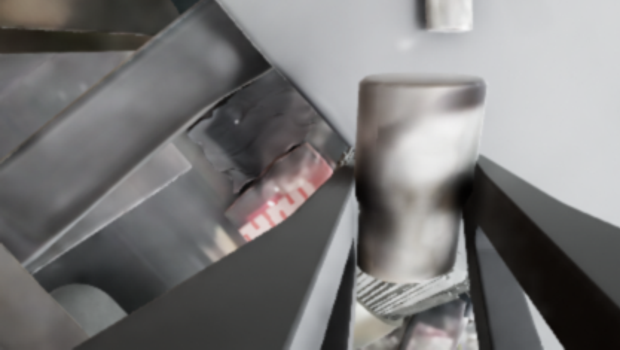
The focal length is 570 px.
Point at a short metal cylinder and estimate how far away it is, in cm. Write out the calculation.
Position in the image: (409, 239)
Opposite edges: (411, 282), (423, 73)
Span in the image = √((423 - 411)² + (282 - 73)²) = 209 px
True span ≈ 3.7 cm
Distance from the camera = focal length × true span / span in the image = 570 × 3.7 / 209 = 10.1 cm
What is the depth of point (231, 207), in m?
0.682
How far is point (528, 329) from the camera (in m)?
0.089
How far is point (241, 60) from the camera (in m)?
0.251
